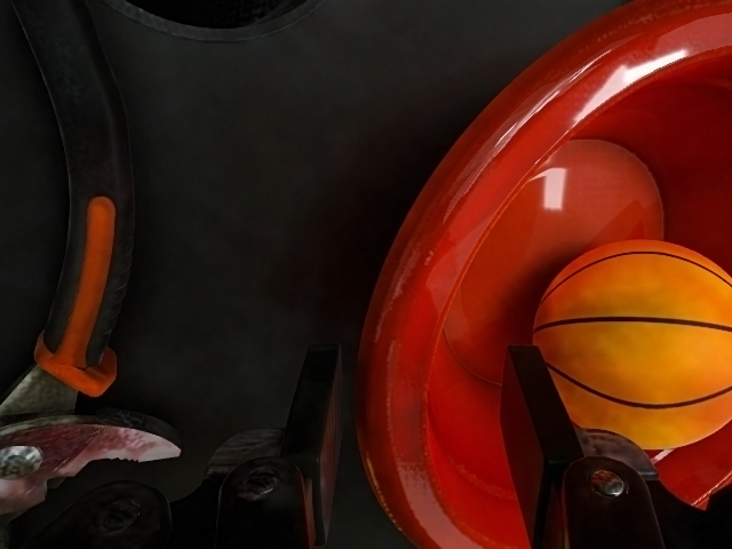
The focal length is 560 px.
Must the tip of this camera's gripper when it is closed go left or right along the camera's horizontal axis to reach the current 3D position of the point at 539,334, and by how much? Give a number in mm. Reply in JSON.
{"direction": "right", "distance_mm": 40}

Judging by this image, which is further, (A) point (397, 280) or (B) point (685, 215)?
(B) point (685, 215)

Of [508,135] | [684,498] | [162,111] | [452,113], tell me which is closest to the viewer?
[508,135]

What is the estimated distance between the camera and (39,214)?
0.13 metres

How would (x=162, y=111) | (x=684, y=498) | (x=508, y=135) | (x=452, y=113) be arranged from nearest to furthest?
1. (x=508, y=135)
2. (x=162, y=111)
3. (x=452, y=113)
4. (x=684, y=498)

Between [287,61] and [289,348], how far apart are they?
8.0 cm

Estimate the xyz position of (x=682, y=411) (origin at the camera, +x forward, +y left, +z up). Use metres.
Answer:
(0.139, -0.081, -0.035)

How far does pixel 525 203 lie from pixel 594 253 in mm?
26

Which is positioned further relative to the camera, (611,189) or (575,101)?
(611,189)

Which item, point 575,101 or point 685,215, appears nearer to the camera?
point 575,101

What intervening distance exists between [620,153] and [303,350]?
12.0cm

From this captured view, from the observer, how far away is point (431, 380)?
0.494ft

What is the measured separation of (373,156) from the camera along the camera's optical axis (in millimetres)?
152

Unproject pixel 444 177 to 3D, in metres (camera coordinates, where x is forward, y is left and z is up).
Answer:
(0.106, -0.015, 0.018)

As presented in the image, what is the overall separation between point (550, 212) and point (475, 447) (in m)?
0.08

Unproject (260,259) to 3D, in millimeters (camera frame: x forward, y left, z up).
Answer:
(153, 29, 4)

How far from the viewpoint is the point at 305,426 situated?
97 mm

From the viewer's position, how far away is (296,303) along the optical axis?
0.16m

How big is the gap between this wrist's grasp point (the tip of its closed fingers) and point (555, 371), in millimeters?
52

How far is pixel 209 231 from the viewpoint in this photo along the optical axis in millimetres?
146

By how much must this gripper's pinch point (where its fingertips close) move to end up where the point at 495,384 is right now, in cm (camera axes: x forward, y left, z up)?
(7.2, -3.5, -1.8)

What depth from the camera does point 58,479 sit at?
15.0cm

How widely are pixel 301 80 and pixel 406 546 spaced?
177 millimetres

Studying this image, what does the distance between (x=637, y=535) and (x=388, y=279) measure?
0.198 feet

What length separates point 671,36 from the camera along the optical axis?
106 millimetres

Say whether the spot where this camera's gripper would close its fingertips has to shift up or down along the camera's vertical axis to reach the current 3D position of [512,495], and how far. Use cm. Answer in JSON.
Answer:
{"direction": "down", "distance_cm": 4.7}

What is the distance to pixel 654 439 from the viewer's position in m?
0.15
